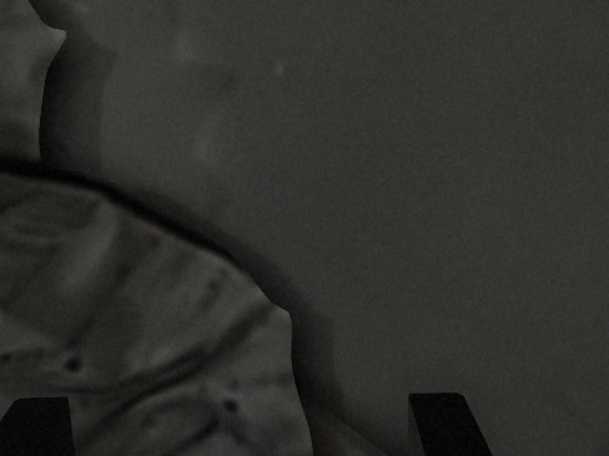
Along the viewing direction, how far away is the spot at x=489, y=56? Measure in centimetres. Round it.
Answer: Maybe 21 centimetres.
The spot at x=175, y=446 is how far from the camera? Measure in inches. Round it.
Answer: Around 6 inches.
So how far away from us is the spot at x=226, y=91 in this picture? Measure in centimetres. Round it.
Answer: I'd estimate 20 centimetres.
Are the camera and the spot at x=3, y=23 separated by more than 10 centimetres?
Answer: Yes
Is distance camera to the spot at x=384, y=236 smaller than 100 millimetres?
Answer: No
